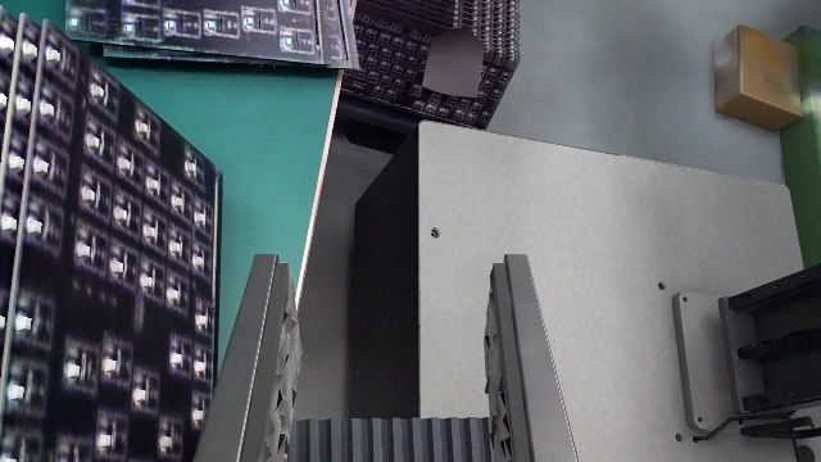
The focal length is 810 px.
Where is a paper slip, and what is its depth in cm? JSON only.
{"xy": [457, 66], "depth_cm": 109.3}
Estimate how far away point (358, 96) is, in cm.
112.8
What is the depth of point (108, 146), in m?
0.279
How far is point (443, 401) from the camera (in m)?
0.868
